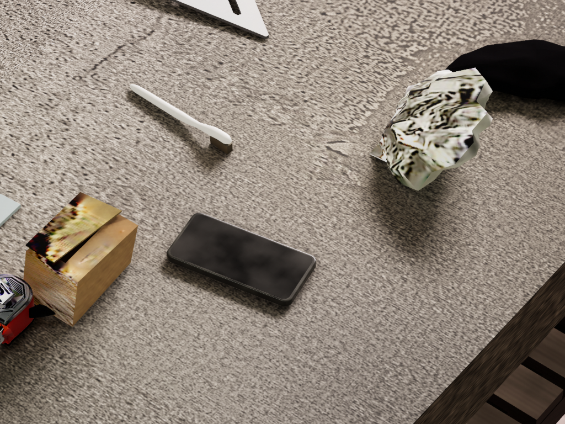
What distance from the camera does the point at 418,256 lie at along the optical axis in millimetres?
2318

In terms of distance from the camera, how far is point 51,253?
7.273 feet

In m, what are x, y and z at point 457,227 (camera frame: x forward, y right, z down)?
(2.346, 0.190, 0.017)

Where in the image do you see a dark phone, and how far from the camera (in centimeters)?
[261,256], 230.3 centimeters

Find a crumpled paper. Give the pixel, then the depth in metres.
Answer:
[446, 122], 2.356 metres

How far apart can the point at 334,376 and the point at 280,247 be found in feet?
0.577

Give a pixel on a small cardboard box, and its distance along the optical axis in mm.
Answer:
(60, 264), 2215 mm

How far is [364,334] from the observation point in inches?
88.40

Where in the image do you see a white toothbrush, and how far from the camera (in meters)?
[217, 134], 2.409 meters

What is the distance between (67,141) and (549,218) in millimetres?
547

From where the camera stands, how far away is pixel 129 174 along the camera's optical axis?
2.397m

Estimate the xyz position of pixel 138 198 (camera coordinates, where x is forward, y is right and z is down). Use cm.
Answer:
(237.3, -15.9, -1.5)

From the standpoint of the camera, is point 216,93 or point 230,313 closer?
point 230,313

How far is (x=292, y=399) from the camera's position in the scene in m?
2.189

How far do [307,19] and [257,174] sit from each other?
258mm

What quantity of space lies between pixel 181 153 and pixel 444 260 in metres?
0.329

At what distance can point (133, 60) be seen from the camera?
8.263 feet

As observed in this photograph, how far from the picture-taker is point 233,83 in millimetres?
2494

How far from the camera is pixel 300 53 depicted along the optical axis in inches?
99.50

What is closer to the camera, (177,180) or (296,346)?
(296,346)

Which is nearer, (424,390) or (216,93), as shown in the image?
(424,390)
